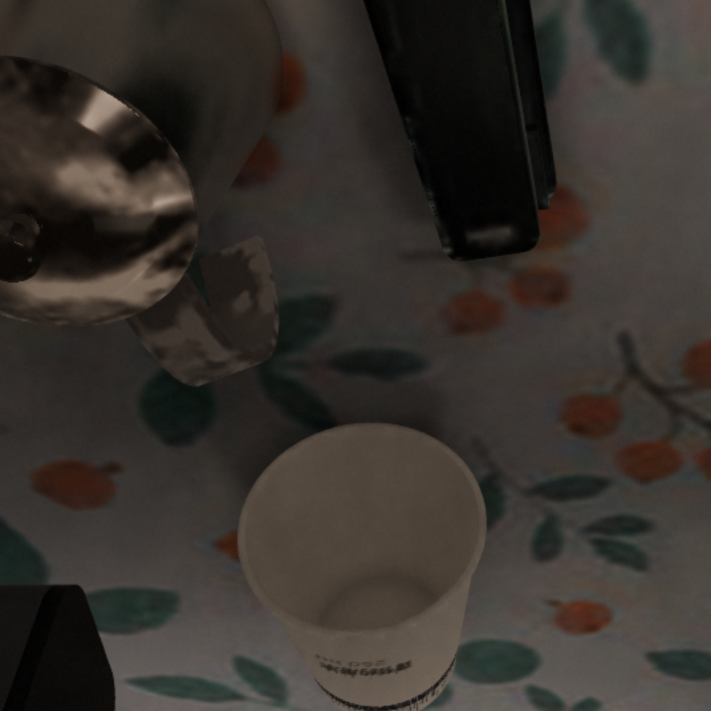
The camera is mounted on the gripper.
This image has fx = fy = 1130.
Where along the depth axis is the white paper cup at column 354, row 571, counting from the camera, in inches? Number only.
16.3
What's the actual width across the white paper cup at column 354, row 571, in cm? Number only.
7.1
